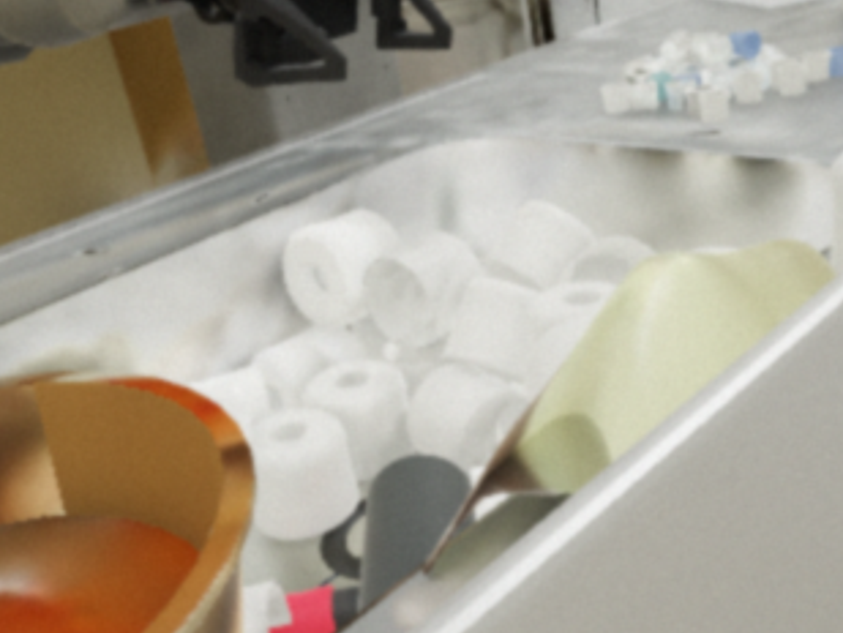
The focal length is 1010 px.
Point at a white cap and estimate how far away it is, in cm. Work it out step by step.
Location: (435, 274)
Opposite edges: (371, 318), (477, 261)
Apparent size = √((477 - 371)² + (318 - 261)²) = 120 px
Real size ≈ 7.4 cm
Depth = focal length · real size / apparent size = 1010 · 7.4 / 120 = 62.3 cm
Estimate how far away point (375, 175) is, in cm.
67.7
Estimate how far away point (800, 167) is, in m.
0.551
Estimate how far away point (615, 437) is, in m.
0.258
